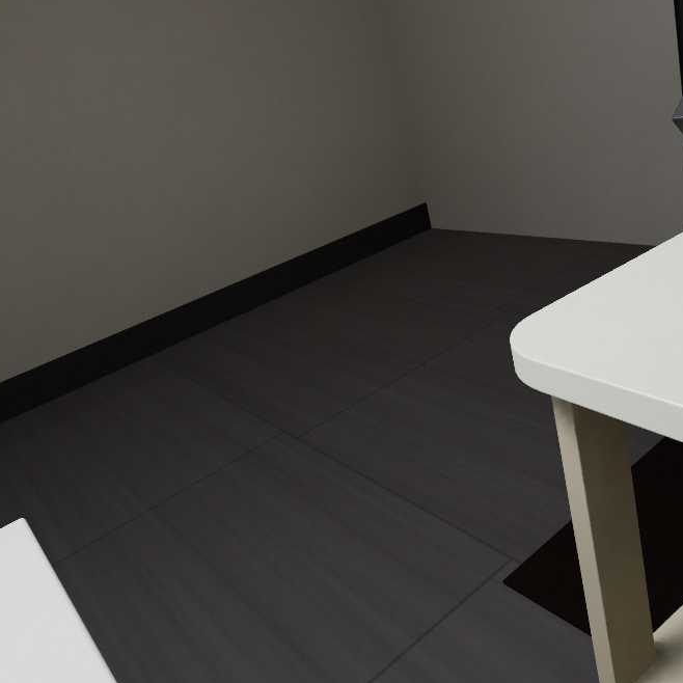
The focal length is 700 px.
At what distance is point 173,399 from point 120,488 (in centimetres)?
36.2

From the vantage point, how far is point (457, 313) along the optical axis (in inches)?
70.26

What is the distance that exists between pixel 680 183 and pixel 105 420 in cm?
155.1

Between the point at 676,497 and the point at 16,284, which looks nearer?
the point at 676,497

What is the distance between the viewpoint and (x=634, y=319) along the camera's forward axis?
26.7 centimetres

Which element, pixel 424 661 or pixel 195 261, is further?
pixel 195 261

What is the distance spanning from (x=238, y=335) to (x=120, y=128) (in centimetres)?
66.2

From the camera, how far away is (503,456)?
118.2 cm

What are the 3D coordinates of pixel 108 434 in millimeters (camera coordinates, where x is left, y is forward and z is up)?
(533, 1641, -208)

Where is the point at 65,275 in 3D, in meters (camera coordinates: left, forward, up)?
(0.740, 1.890, 0.181)

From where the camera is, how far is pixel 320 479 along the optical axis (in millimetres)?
1258

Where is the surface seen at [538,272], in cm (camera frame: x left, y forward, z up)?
(-54.4, 191.2, 19.3)

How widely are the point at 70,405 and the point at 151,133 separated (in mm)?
773

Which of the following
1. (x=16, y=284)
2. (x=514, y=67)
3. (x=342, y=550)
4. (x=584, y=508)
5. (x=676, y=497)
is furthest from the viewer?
(x=514, y=67)

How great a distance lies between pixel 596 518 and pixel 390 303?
1.676 m

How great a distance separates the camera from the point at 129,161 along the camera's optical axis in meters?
1.924

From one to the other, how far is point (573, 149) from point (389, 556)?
4.566 feet

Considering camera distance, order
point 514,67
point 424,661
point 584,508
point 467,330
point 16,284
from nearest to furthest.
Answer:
point 584,508 → point 424,661 → point 467,330 → point 16,284 → point 514,67

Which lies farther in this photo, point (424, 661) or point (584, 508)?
point (424, 661)

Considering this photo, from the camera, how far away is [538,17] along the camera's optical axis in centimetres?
185.4

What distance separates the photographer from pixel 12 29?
1.697m

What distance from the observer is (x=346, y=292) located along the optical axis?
2.158 m

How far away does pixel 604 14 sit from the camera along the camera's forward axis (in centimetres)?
170.1
